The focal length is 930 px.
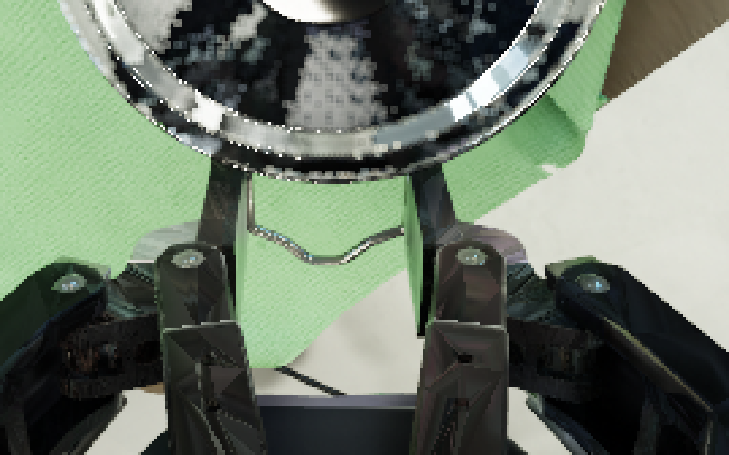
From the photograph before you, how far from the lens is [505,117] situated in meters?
0.173

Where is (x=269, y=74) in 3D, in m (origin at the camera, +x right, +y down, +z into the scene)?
(-0.018, -0.029, 0.170)

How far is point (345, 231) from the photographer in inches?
10.95

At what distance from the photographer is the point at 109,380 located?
15.5 centimetres

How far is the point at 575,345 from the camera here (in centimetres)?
15.4

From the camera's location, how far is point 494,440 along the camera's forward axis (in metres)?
0.119

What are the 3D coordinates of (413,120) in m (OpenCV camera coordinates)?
(0.009, -0.021, 0.176)

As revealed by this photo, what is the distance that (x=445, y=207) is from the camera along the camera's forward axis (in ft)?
0.579

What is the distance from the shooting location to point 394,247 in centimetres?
28.5

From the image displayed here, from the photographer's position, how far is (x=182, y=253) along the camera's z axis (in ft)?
0.513

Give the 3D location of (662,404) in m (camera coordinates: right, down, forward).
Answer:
(0.042, 0.025, 0.139)

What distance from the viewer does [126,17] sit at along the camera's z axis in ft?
0.539
